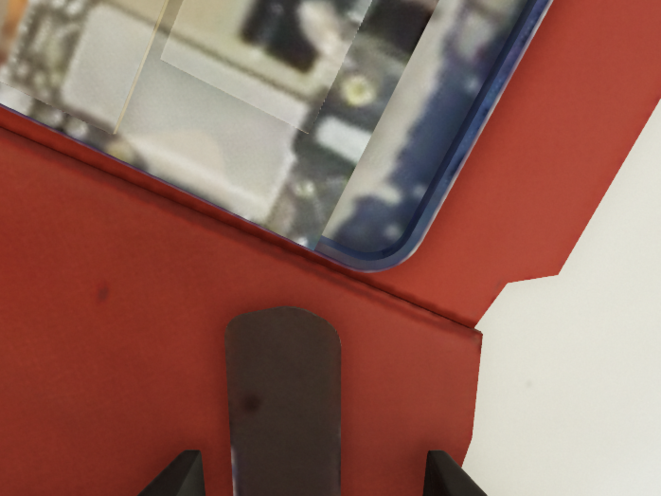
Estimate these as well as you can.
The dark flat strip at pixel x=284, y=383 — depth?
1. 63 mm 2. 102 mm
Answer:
2
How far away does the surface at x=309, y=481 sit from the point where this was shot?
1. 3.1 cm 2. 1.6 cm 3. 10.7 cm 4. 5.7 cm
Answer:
3
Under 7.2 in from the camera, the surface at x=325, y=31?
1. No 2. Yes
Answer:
2
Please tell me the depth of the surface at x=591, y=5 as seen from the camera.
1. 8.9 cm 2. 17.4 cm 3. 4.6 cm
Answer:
1
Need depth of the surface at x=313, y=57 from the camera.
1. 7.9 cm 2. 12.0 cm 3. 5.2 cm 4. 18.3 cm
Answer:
1
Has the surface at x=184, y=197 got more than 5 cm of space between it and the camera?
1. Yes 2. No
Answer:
1
